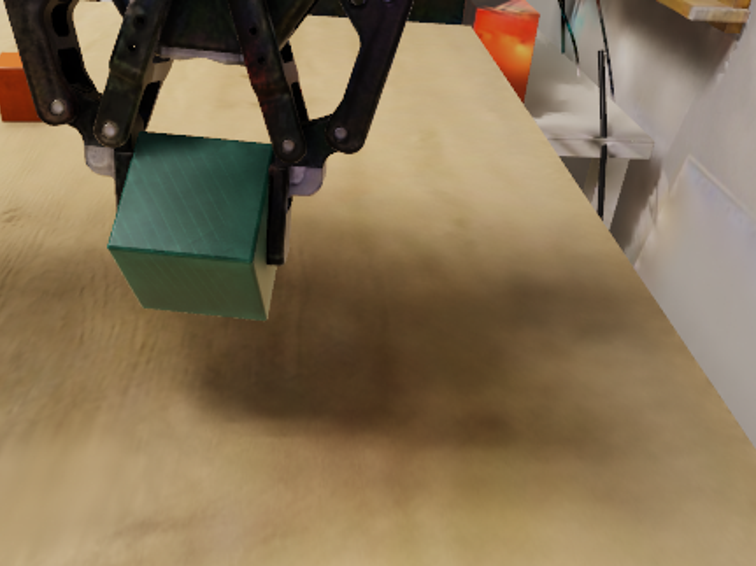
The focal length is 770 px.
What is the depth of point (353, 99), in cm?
26.2
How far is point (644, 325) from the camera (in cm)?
39.4
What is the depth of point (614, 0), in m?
1.29
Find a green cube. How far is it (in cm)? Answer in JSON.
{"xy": [172, 261], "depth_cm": 26.7}
